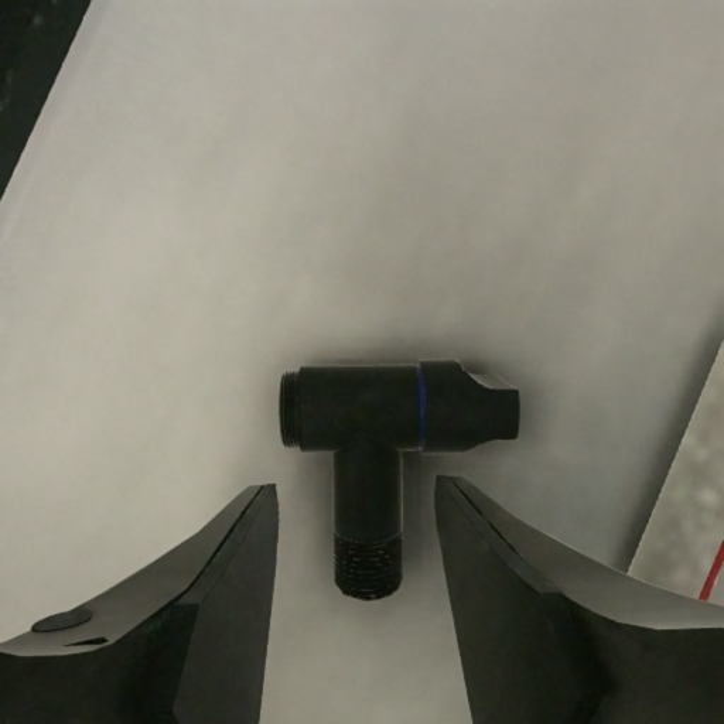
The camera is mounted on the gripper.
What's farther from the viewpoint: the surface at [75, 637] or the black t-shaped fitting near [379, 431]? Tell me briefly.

The black t-shaped fitting near [379, 431].

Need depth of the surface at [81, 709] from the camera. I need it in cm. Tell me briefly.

Maybe 5.2 cm.

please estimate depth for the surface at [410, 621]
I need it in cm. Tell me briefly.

It's about 18.0 cm away.

